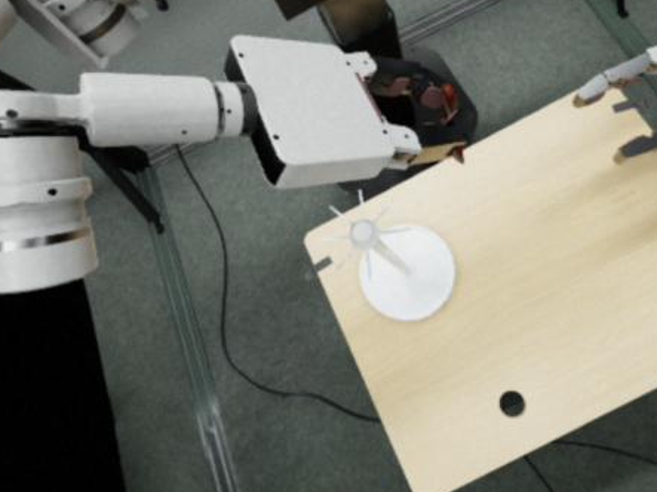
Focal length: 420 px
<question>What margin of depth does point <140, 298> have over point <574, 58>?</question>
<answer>0.36 meters</answer>
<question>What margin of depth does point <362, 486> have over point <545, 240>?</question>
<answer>0.62 meters</answer>
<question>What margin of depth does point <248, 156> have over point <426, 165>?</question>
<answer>0.50 meters</answer>
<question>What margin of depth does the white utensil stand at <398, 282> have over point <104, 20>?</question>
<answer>0.25 meters</answer>
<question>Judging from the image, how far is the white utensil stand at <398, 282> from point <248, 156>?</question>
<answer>1.12 meters</answer>
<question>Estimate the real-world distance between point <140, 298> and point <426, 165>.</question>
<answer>1.27 meters</answer>
